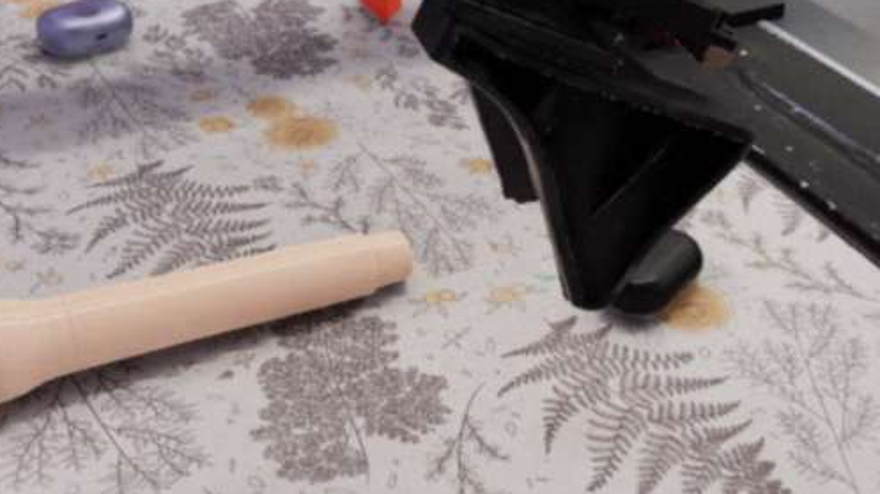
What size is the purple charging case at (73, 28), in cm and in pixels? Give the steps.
Real size ≈ 6.4 cm
Opposite edges: (37, 37), (131, 14)
Apparent size = √((131 − 37)² + (37 − 14)²) = 97 px
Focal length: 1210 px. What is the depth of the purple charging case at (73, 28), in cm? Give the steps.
Depth = focal length × real size ÷ apparent size = 1210 × 6.4 ÷ 97 = 79.8 cm
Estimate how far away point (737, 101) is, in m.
0.836
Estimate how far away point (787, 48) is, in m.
0.907
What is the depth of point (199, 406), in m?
0.552
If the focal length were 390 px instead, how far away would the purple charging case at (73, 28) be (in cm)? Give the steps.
Depth = focal length × real size ÷ apparent size = 390 × 6.4 ÷ 97 = 25.7 cm
